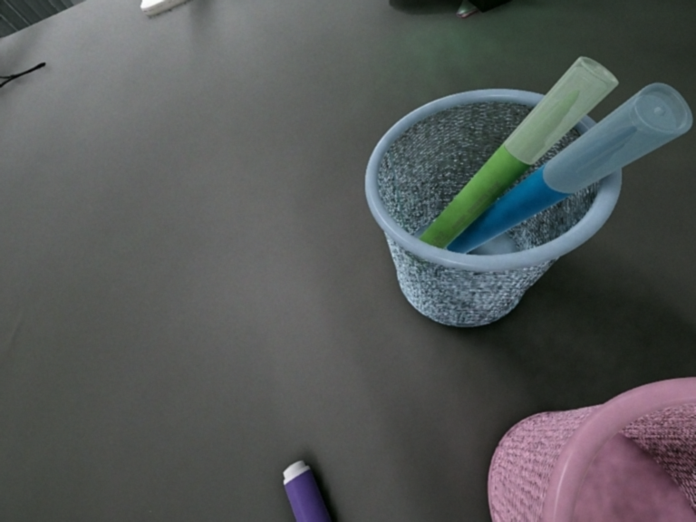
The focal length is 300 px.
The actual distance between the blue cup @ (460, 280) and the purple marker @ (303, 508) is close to 137 mm.
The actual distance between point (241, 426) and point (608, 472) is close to 194 mm.
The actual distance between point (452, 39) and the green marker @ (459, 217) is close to 281 mm.
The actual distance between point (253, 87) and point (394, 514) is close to 437 mm.
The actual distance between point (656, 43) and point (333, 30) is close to 337 mm.
